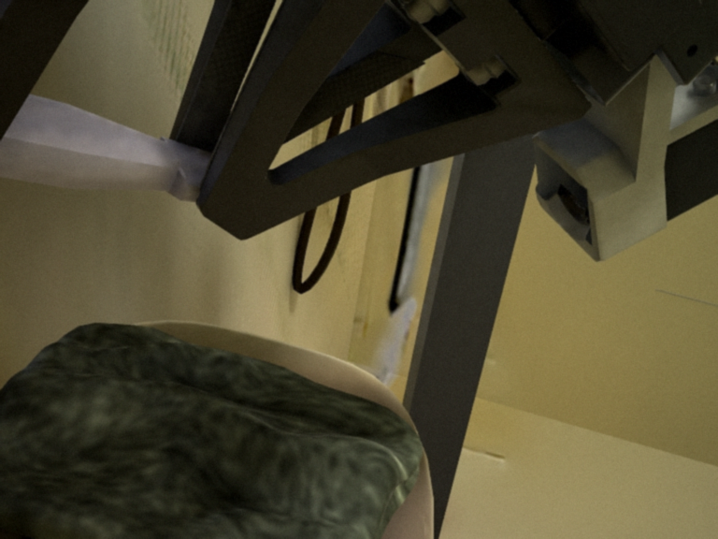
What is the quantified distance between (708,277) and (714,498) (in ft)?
1.227

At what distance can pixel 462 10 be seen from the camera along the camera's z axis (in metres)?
0.182

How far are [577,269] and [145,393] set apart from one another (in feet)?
4.386

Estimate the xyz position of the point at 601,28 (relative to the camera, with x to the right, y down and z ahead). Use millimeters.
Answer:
(42, -42, 172)

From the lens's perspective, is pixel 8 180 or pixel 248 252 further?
pixel 248 252

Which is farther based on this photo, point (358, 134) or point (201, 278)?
point (201, 278)

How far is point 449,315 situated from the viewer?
0.639 metres

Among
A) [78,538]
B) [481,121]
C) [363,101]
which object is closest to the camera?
[481,121]

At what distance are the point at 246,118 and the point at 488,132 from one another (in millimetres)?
51

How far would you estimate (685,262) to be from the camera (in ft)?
4.940

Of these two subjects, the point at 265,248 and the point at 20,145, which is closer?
the point at 20,145

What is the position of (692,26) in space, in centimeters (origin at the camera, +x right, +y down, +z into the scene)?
(6.1, -4.4, 18.1)

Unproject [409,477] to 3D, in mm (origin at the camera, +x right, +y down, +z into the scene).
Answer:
(16, 64, 305)

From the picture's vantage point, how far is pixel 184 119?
21.9 centimetres

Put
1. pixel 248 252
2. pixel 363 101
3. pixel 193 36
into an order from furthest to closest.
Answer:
1. pixel 363 101
2. pixel 248 252
3. pixel 193 36

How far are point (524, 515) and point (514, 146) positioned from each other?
41.48 inches

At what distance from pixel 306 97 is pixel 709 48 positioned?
0.253 feet

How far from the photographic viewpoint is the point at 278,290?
3.755 feet

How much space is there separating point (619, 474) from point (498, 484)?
0.213 m

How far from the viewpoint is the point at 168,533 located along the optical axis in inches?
10.40

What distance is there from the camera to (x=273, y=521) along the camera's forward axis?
0.265 m

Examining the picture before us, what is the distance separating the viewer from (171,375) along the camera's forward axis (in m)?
0.315

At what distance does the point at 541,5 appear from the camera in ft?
0.613
